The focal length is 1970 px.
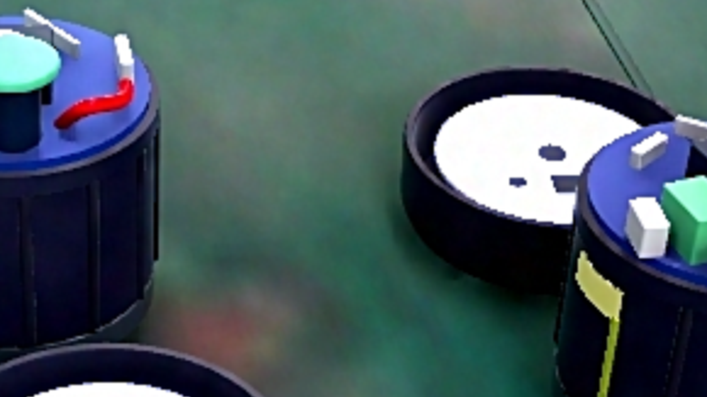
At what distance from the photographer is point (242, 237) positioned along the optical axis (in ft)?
1.418

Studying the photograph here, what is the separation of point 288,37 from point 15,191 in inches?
6.17

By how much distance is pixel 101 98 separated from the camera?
36.4 centimetres

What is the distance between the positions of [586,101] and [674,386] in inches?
4.71

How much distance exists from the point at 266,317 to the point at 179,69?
10.1 cm

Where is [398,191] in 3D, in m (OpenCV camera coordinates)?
(0.010, -0.002, 0.451)

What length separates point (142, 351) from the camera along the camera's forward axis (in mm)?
365

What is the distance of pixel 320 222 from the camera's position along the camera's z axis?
439 millimetres

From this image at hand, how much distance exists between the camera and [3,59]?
1.161ft

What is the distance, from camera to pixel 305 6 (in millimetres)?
520

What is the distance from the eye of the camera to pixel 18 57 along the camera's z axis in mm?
355

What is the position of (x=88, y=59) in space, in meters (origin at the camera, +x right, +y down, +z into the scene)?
(-0.052, -0.027, 0.391)

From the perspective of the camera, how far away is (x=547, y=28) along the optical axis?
519 millimetres

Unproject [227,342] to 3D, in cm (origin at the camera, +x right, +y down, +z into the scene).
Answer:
(-2.6, 2.9, 40.2)

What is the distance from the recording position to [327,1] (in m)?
0.523
